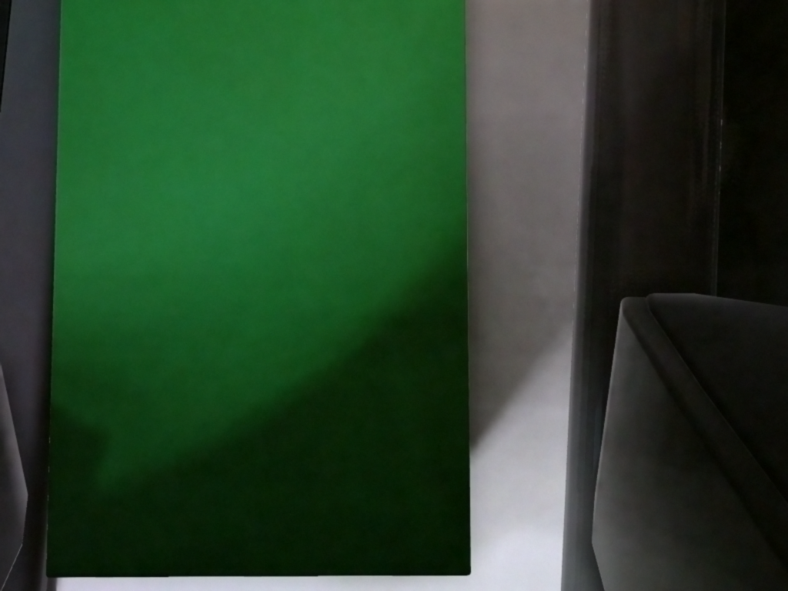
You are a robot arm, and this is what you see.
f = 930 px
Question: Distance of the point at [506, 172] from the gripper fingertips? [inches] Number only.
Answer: 1.4

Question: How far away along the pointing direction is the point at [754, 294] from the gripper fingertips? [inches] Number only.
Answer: 3.0

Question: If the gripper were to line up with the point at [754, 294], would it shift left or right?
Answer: right

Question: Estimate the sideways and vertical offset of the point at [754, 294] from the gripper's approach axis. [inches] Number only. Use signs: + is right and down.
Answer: (2.7, 1.2)

